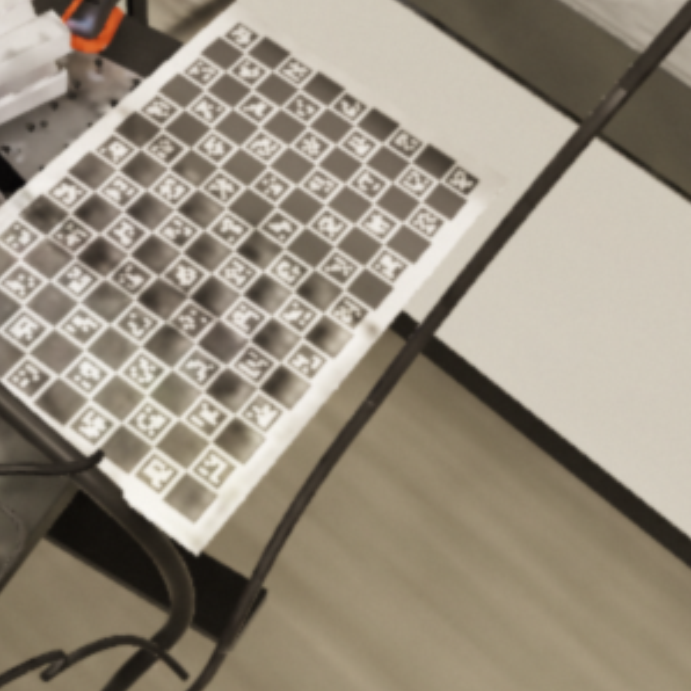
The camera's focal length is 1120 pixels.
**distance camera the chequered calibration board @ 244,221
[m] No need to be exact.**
0.62 m

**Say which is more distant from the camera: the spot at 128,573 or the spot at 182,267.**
The spot at 128,573

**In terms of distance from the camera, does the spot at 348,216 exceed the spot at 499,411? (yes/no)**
No

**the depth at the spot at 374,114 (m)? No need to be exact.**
0.68 m

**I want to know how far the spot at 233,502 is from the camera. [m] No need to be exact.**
0.53 m

